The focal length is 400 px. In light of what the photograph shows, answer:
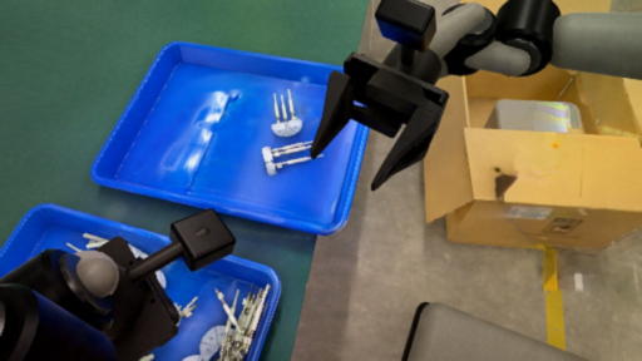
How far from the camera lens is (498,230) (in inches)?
41.81

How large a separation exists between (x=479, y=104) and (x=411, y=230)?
1.758ft

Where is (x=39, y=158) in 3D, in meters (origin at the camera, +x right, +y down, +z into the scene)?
(-0.390, -0.030, 0.554)

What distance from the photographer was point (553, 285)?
1108 mm

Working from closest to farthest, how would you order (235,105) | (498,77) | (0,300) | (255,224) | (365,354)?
(0,300), (255,224), (235,105), (365,354), (498,77)

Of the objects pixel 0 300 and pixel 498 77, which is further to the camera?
pixel 498 77

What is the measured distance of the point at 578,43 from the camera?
375 millimetres

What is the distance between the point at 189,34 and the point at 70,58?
0.632ft

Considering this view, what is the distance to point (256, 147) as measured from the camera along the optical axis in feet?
1.766

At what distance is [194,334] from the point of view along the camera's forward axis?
0.432 meters

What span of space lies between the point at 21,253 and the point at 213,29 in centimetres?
41.8

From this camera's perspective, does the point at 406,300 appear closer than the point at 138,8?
No

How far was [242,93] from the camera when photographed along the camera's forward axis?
58.3 cm

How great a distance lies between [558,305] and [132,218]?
3.587ft

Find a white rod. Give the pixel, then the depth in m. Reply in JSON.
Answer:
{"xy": [241, 336], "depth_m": 0.402}

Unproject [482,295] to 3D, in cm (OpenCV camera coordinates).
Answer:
(44.6, 31.7, 110.7)

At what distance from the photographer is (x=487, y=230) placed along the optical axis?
107.0 centimetres

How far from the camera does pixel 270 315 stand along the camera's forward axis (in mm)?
410
